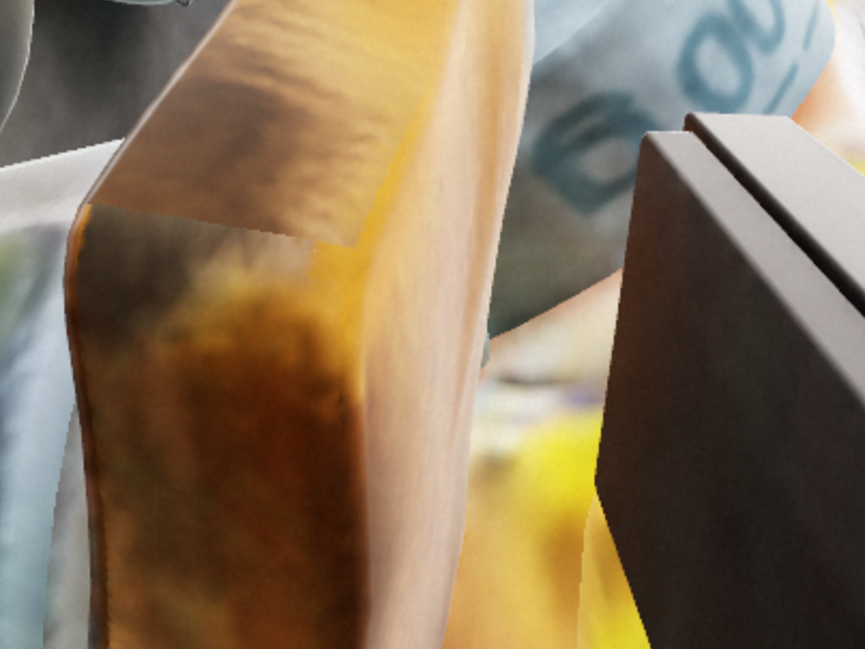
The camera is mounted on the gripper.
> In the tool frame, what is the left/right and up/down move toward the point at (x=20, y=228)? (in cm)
left: 3.1 cm / down: 1.4 cm
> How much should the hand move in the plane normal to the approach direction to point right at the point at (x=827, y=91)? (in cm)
right: 8.7 cm / down: 1.9 cm
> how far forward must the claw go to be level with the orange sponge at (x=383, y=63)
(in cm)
1.7 cm
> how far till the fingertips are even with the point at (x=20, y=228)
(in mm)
47 mm
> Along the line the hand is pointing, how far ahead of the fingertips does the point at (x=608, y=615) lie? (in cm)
4.8 cm
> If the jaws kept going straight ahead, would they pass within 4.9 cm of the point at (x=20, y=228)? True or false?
true
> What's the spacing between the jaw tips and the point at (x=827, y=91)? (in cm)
15.4 cm
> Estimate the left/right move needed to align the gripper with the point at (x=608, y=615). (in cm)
right: 3.8 cm
